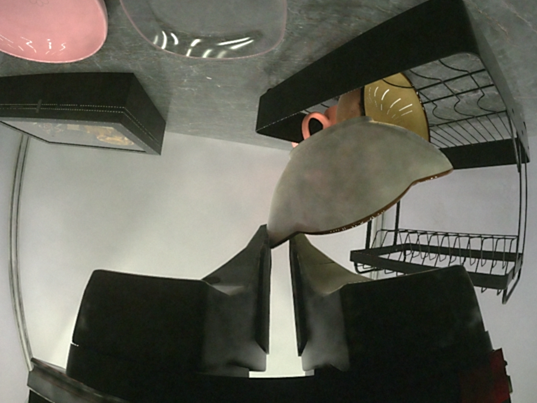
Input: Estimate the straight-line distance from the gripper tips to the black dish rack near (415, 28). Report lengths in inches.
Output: around 6.1 in
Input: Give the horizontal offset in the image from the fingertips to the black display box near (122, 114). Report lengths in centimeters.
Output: left: 20.9 cm
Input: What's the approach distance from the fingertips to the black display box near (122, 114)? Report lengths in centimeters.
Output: around 20.3 cm
